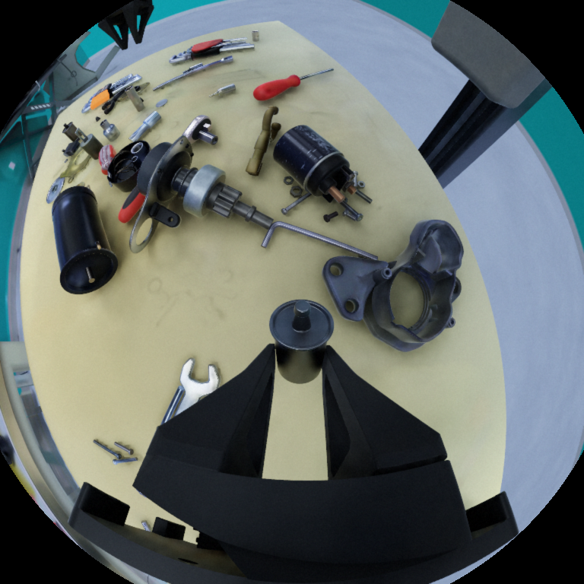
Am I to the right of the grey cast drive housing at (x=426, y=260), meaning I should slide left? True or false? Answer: False.
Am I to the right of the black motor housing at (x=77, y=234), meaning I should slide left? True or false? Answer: True.
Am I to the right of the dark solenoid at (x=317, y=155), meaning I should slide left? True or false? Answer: False.
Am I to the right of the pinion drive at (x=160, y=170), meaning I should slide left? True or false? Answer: True.
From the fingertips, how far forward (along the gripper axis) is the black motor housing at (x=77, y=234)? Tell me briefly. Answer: 54 mm along the approach axis.
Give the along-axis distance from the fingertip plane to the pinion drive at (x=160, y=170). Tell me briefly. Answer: 79 mm along the approach axis.
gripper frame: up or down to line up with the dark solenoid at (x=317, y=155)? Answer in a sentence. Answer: It's up.
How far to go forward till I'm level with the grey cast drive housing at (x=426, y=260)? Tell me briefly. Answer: The grey cast drive housing at (x=426, y=260): 97 mm.
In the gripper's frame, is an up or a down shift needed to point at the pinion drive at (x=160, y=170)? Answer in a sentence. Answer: The gripper should go up.
